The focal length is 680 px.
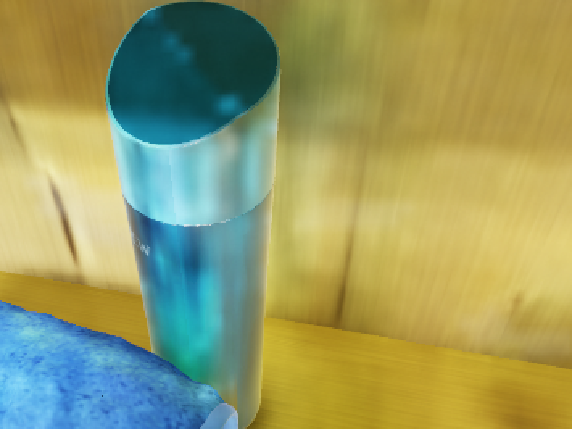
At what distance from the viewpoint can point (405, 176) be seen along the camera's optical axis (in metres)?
0.295

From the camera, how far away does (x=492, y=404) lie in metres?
0.331

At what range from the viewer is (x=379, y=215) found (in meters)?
0.310

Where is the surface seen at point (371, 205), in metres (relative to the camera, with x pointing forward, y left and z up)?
(0.307, -0.034, 0.002)

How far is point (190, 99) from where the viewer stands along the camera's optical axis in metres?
0.202

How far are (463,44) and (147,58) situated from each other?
0.110m

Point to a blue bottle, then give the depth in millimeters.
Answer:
[198, 270], 229 millimeters

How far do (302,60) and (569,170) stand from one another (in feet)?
0.353

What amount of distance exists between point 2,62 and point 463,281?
226 mm

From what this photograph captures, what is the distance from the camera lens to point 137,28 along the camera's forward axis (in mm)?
219

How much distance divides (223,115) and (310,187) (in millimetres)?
113

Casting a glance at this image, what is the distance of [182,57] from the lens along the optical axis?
21.0 cm

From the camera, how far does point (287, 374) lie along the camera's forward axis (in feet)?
1.104

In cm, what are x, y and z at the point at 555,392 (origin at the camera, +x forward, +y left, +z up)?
(33.8, -12.4, -8.6)

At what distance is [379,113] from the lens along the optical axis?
27.9 cm
